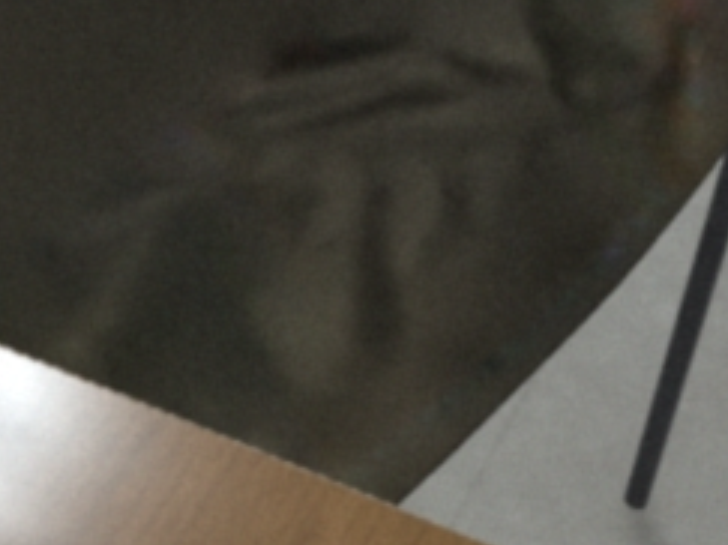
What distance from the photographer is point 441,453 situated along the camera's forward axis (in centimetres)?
91.6

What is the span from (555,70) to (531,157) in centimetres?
4.9

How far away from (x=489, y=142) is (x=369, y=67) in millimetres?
80

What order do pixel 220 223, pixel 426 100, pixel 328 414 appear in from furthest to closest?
pixel 426 100, pixel 220 223, pixel 328 414

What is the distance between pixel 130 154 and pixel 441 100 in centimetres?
17.1

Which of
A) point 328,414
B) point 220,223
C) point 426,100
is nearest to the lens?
point 328,414

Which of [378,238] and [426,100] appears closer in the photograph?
[378,238]

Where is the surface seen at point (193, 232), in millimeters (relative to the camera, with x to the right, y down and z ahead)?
(-80, -19, 968)

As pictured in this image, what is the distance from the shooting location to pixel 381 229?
0.991m

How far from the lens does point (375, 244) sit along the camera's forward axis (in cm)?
98.4

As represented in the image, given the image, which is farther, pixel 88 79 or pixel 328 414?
pixel 88 79

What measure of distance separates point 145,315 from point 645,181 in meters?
0.250

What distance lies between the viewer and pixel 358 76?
1.063 meters

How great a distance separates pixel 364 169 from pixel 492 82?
84 mm

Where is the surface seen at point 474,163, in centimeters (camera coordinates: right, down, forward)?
(5.4, -5.4, 102.6)

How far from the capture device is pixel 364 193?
1.009 metres

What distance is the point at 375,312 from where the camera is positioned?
0.959 m

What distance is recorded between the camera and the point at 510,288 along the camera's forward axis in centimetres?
97.7

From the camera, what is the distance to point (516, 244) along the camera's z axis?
992 mm

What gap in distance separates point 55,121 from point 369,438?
0.217m

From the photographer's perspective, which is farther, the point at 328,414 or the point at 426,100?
the point at 426,100

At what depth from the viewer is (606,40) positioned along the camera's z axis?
1.035 meters

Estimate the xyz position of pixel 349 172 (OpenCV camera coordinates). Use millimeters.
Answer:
(-8, -49, 1018)
